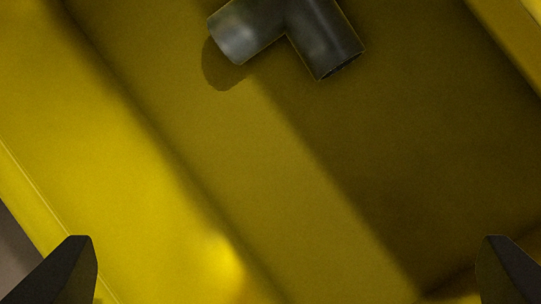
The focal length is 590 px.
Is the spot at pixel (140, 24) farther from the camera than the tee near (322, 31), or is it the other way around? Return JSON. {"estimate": "spot at pixel (140, 24)"}
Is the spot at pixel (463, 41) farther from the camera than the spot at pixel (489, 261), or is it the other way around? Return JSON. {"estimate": "spot at pixel (463, 41)"}
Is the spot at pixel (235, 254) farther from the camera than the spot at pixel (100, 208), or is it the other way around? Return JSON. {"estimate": "spot at pixel (235, 254)"}
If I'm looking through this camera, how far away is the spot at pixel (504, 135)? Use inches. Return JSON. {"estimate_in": 8.3}
